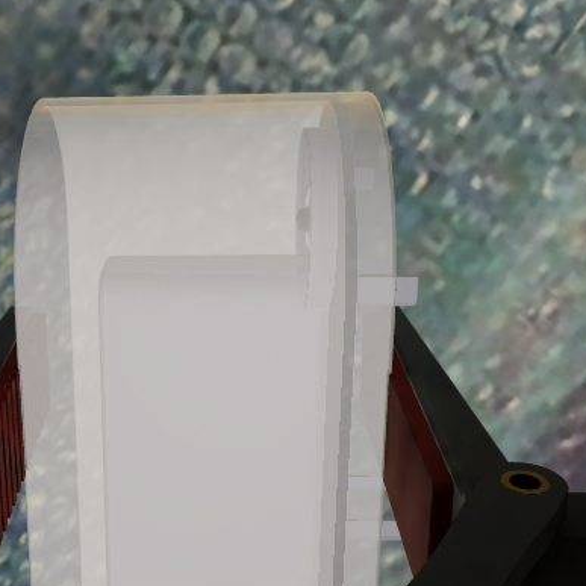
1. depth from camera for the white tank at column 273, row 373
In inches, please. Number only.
7.0
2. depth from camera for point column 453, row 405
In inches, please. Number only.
6.5
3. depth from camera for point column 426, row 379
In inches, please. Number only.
6.8
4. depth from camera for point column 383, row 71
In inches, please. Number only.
11.0
